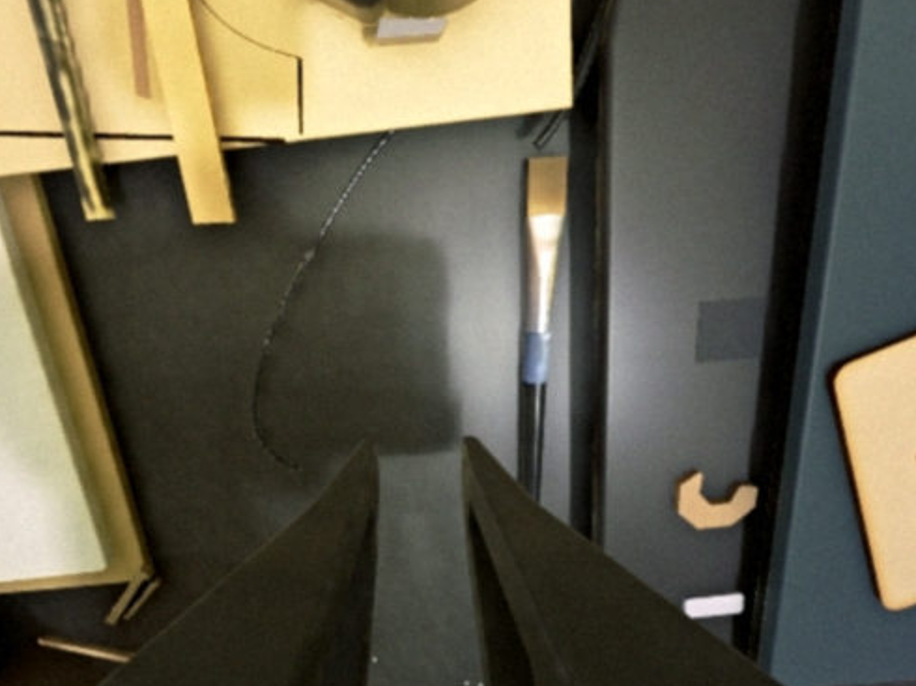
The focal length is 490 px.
Query: How far do the fingertips need to slide left or right to match up with the short tan wood strip?
Result: 55 mm to the left
Query: How far should the hand move laterally to line up with the paintbrush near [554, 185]?
Result: 40 mm to the right
Query: gripper has to go left to reach the small tan curved offcut? Yes or no?
Result: no
